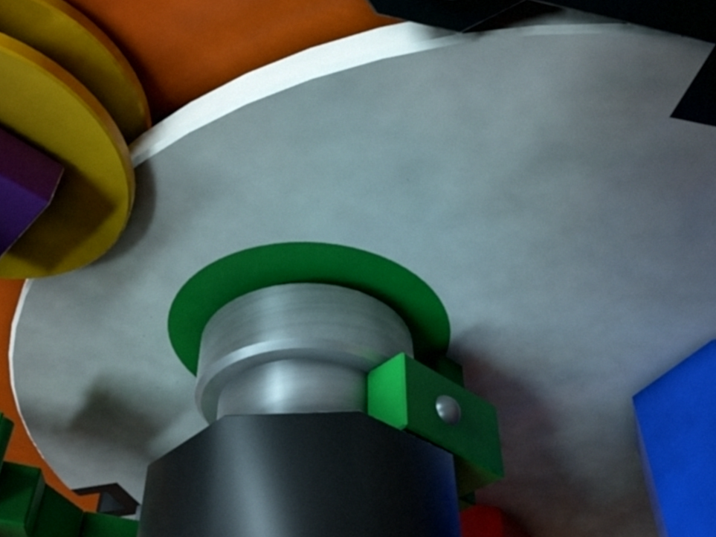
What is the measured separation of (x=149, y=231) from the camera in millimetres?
97

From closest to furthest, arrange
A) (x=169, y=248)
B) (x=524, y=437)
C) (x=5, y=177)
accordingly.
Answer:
(x=5, y=177) → (x=169, y=248) → (x=524, y=437)

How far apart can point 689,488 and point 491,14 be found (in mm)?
69

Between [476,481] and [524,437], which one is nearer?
[476,481]

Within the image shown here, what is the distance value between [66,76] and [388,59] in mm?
31

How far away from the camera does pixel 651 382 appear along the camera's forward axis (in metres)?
0.120

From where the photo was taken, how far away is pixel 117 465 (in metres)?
0.138

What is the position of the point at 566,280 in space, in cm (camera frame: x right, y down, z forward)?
(2.6, 0.1, 10.3)

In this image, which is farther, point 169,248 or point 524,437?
point 524,437

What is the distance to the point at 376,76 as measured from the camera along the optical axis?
0.081m

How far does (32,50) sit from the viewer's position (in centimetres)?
7.8

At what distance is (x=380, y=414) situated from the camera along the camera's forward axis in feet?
0.305

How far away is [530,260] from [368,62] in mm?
34

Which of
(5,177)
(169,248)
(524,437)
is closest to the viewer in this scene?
(5,177)

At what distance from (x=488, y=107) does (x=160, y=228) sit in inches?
1.58

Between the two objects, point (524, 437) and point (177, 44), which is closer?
point (177, 44)

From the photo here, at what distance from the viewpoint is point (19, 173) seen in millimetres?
80

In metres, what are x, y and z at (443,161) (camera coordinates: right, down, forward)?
(0.009, -0.012, 0.089)

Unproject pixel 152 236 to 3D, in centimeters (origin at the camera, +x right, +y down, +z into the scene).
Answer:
(-2.4, -0.4, 9.8)

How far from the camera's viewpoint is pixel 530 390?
0.398ft

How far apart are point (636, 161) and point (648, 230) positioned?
11mm

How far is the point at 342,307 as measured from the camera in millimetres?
99
